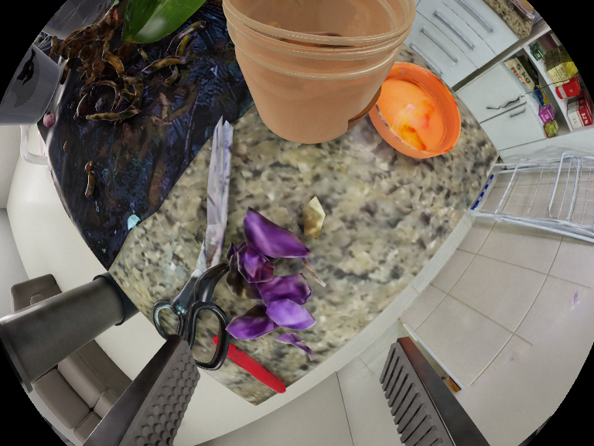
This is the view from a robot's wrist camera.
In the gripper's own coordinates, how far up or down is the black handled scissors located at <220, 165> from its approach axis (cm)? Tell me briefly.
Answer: Move the gripper 7.5 cm up.
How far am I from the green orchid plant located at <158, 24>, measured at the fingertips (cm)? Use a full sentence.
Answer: The Euclidean distance from the gripper fingertips to the green orchid plant located at <158, 24> is 27.2 cm.
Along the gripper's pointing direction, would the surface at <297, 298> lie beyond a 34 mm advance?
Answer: yes
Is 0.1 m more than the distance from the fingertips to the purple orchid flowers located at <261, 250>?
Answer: yes
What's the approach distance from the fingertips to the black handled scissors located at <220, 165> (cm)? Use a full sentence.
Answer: Along where the gripper points, the separation between its tips and the black handled scissors located at <220, 165> is 8.0 cm.
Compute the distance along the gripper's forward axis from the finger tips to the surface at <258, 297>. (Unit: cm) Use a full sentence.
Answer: Measured along the approach axis, the fingertips are short of the surface at <258, 297> by 5.4 cm.
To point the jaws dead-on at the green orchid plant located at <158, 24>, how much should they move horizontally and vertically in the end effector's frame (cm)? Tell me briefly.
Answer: Move the gripper 12.7 cm left and 22.4 cm up.
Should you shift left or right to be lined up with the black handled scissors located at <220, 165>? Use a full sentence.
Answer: Compared with the jaws, the black handled scissors located at <220, 165> is off to the left.
